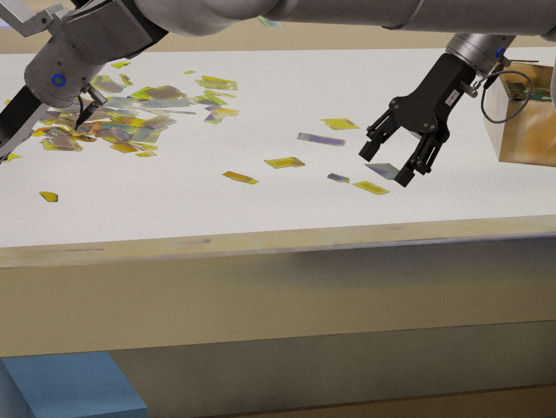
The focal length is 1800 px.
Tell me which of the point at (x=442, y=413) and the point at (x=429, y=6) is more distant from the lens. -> The point at (x=442, y=413)
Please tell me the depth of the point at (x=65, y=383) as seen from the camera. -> Roughly 6.3 ft
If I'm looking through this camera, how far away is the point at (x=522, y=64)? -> Roughly 7.2 ft
